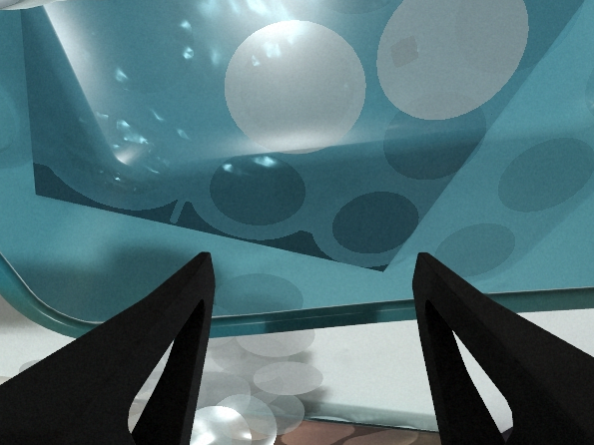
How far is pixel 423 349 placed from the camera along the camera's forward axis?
123 mm

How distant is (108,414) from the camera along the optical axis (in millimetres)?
69

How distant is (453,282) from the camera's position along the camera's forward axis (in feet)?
0.343

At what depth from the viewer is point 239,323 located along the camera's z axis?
0.557 ft

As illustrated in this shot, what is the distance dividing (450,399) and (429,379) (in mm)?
11

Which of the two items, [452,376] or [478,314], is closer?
[478,314]

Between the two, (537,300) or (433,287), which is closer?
(433,287)

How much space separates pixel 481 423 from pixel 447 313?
0.097 feet

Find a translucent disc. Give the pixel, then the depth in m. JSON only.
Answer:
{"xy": [443, 58], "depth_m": 0.176}

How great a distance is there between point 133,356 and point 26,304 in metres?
0.115

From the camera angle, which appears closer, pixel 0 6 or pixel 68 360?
pixel 68 360

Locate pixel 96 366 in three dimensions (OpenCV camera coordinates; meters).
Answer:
(-0.034, 0.024, 0.072)

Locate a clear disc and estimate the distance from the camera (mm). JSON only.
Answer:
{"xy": [258, 350], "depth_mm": 334}

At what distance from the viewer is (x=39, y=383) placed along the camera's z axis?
0.068 metres

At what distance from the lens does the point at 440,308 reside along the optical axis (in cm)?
10.8

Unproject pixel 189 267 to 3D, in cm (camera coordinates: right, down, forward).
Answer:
(-2.9, 1.2, 11.6)

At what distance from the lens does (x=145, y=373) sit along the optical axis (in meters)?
0.083

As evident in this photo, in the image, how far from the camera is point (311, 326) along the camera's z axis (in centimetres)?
17.1
